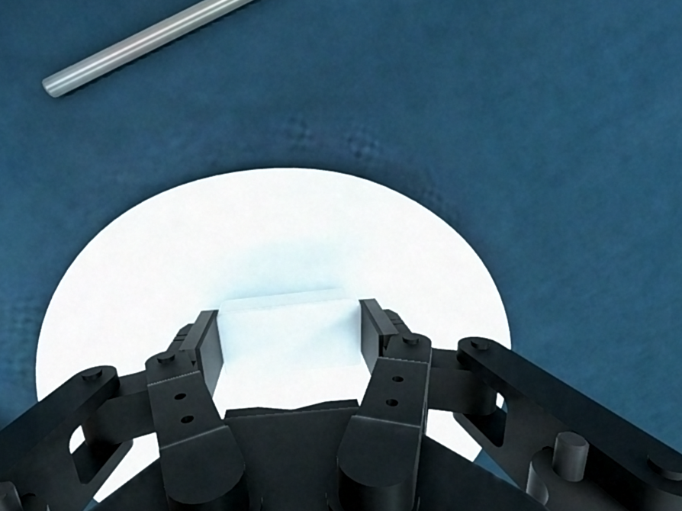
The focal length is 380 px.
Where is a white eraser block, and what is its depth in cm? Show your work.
Location: (256, 347)
Edges: (219, 337), (360, 325)
Size in the image = sqrt((360 - 219)^2 + (337 - 325)^2) = 142 px
Real size ≈ 5.5 cm
Distance = focal length * real size / size in the image = 380 * 5.5 / 142 = 14.7 cm
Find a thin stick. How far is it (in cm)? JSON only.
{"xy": [109, 58], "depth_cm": 12.7}
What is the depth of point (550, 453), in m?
0.078
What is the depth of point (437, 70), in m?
0.143
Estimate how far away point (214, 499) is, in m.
0.053
